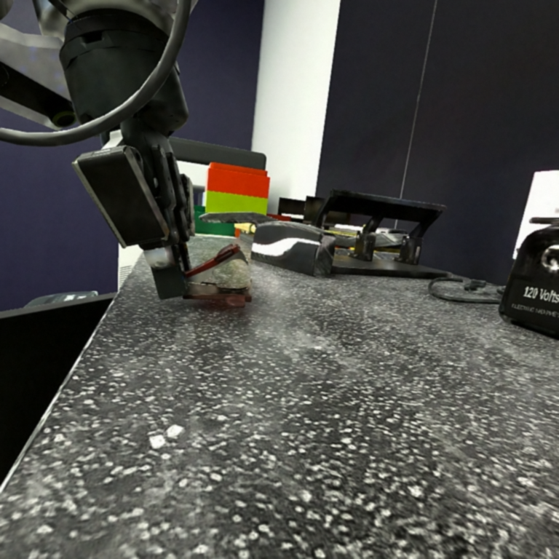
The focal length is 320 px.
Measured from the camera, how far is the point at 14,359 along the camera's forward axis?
0.306 m

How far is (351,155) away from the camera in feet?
3.680

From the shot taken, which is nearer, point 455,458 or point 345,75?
point 455,458

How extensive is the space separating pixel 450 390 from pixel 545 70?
2.156 feet

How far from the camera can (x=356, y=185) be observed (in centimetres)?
108.2

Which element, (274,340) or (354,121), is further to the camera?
(354,121)

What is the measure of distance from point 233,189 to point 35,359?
760 millimetres

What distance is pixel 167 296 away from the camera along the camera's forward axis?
0.794ft

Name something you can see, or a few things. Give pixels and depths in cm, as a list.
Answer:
- black hole punch [413,248]: 64.7 cm

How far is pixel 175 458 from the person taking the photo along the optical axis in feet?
0.337

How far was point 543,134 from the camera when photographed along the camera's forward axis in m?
0.542

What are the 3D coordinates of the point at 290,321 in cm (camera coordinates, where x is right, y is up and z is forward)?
(0.8, -3.2, 25.2)

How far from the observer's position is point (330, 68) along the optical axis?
1301 mm

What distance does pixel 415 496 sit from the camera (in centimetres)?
9.9

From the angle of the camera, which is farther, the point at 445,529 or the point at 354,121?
the point at 354,121

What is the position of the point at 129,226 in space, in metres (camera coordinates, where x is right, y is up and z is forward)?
(-0.094, 0.033, 0.203)

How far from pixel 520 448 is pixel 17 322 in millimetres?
383

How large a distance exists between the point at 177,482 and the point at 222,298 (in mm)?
165
